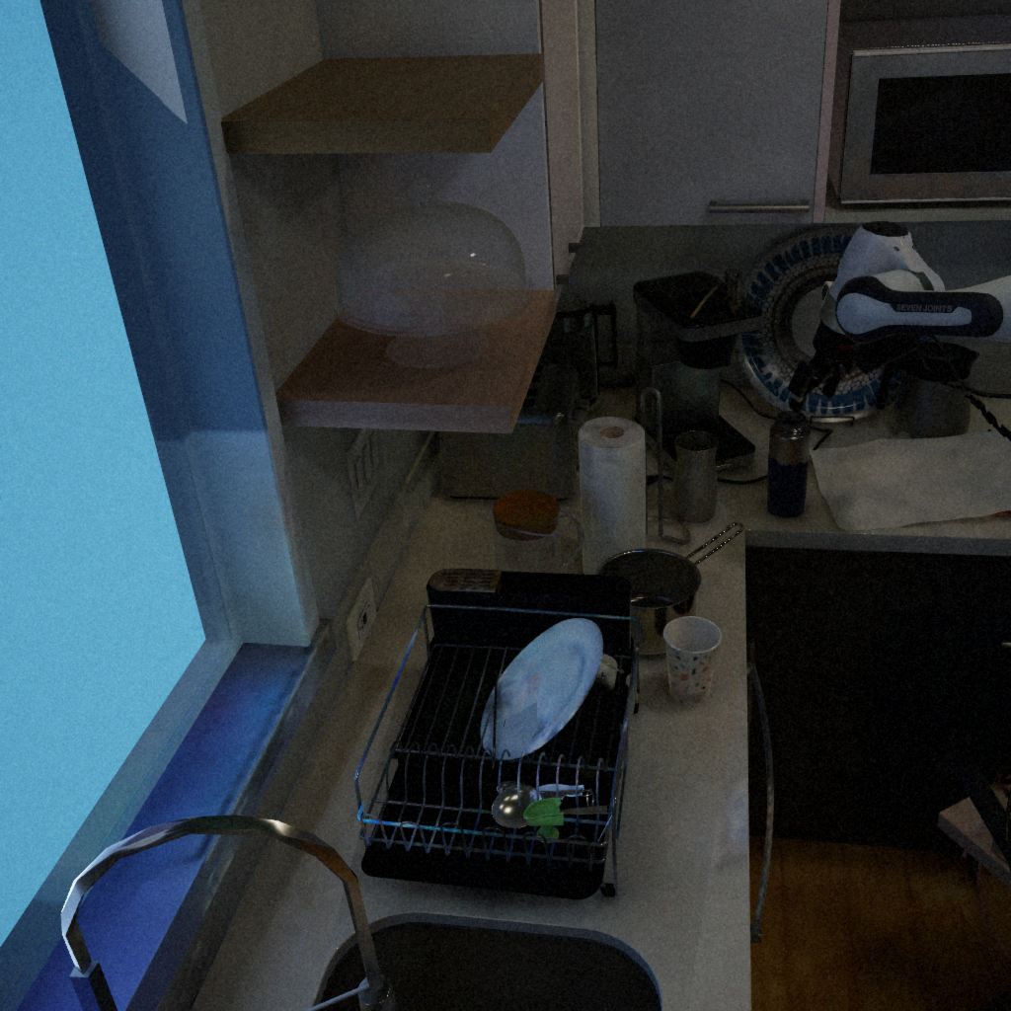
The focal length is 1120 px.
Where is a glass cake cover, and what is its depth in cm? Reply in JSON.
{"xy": [414, 283], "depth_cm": 140.3}
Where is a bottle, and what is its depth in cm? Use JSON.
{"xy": [782, 468], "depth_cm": 206.6}
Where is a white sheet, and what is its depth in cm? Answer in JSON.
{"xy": [881, 496], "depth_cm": 215.9}
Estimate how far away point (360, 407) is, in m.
1.449
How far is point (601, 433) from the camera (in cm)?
188.5
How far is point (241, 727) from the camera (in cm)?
146.6
